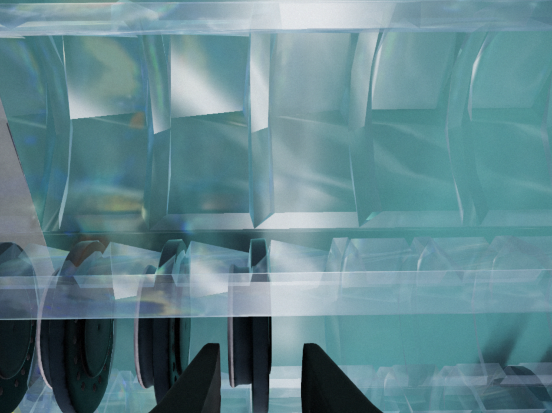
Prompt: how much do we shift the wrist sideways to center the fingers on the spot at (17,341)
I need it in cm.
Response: left 5.7 cm

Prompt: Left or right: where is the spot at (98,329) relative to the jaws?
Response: left

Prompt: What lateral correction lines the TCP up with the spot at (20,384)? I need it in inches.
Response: left 2.3 in

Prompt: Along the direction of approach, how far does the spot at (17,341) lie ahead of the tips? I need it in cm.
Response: ~0.9 cm

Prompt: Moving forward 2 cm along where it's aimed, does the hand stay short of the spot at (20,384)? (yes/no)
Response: no

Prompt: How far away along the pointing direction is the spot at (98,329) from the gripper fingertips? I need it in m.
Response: ~0.009 m

